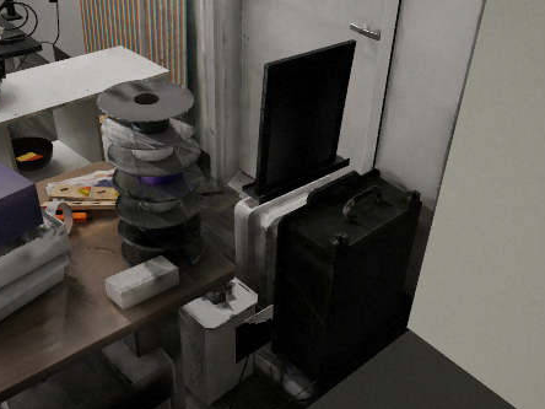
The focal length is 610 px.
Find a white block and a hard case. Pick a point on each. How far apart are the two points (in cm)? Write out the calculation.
White block: pixel (134, 283), depth: about 136.8 cm
Hard case: pixel (332, 286), depth: about 190.8 cm
Difference across the image: about 44.2 cm
Depth difference = 190.8 - 136.8 = 54.0 cm
Distance = sqrt(difference across the image^2 + depth difference^2) = sqrt(44.2^2 + 54.0^2) = 69.8 cm
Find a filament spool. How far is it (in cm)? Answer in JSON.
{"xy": [158, 116], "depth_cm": 126.2}
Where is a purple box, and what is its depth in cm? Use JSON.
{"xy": [3, 197], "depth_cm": 125.1}
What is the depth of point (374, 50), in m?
2.22
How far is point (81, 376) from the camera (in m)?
1.70
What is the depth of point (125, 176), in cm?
142.9
